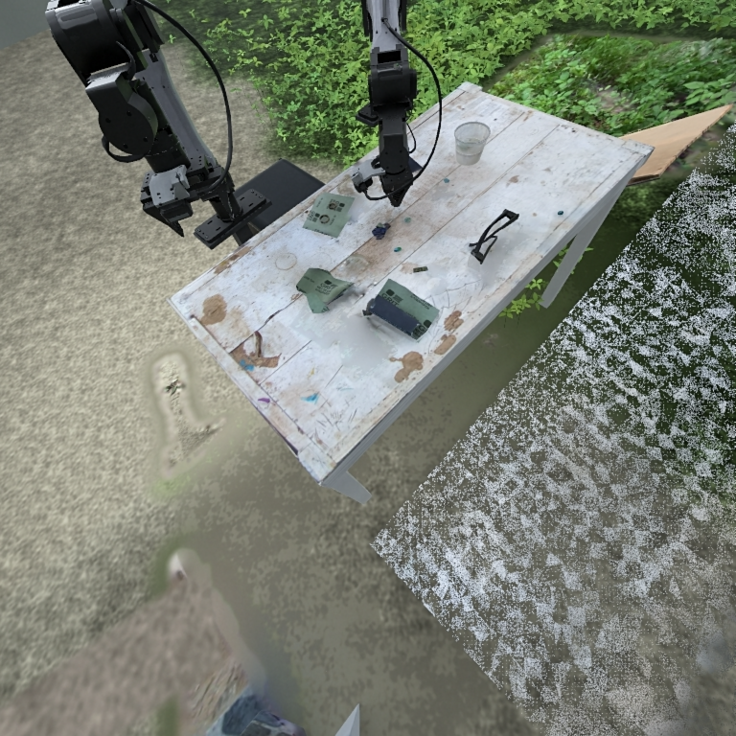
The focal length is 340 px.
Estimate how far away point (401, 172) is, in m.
0.738
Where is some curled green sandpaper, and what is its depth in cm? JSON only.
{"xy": [310, 282], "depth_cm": 77.4}
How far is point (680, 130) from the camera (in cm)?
118.5
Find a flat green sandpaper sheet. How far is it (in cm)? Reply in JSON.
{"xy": [333, 227], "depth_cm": 85.0}
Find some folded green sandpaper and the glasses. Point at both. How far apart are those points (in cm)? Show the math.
Folded green sandpaper: at (395, 296), depth ≈ 73.5 cm
Glasses: at (507, 218), depth ≈ 75.5 cm
Offset in the image plane ≈ 31.1 cm
Depth offset = 75.5 − 73.5 = 2.0 cm
Straight-line distance = √(offset in the image plane² + depth offset²) = √(31.1² + 2.0²) = 31.2 cm
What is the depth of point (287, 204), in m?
1.173
